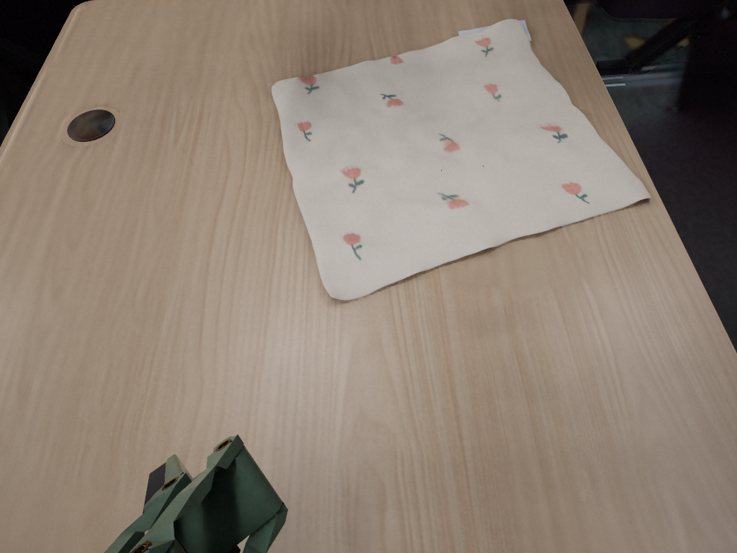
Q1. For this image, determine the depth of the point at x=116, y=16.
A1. 62.9 cm

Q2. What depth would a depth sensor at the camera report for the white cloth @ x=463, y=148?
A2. 45.8 cm

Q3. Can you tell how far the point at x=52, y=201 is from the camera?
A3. 45.7 cm

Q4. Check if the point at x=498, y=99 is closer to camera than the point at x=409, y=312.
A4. No

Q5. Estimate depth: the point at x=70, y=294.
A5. 39.9 cm

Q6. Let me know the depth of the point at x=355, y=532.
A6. 29.4 cm

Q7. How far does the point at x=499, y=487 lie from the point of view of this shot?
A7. 30.3 cm

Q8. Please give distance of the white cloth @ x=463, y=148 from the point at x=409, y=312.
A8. 17.4 cm

